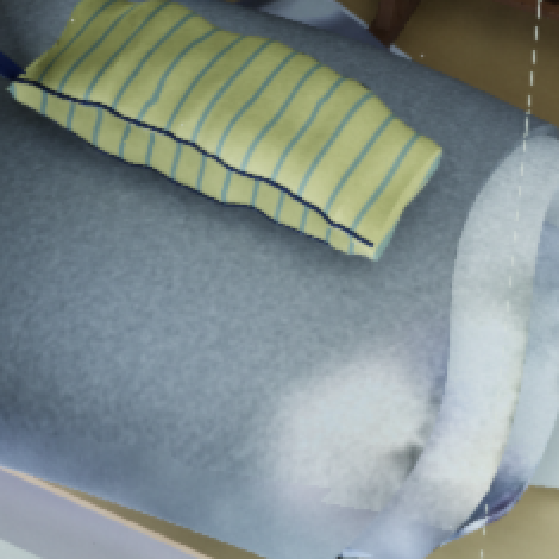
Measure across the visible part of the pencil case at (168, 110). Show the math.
True size ≈ 7.2 cm
Endpoints: (144, 168), (207, 21)
Size in the image = sqrt((207 - 144)^2 + (168 - 21)^2) = 160 px
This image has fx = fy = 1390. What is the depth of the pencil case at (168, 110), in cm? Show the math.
Distance = focal length * true size / size in the image = 1390 * 7.2 / 160 = 62.5 cm
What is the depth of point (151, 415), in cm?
55.6
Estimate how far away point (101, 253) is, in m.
0.60
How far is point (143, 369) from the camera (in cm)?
56.5
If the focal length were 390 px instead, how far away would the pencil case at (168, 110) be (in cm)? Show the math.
Distance = focal length * true size / size in the image = 390 * 7.2 / 160 = 17.6 cm
